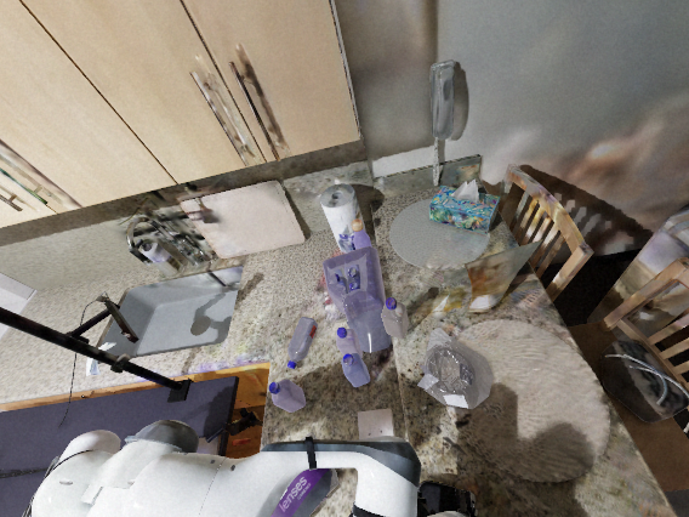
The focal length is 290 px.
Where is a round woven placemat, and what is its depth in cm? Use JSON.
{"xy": [544, 407], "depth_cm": 70.3}
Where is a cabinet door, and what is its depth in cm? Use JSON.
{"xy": [40, 108], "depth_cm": 65.6}
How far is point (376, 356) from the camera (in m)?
0.991
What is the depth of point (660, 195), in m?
1.461
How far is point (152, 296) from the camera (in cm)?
158.7
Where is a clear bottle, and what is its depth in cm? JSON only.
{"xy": [305, 325], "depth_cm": 105.5}
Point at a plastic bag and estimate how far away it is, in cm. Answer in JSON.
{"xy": [470, 382], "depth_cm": 74.2}
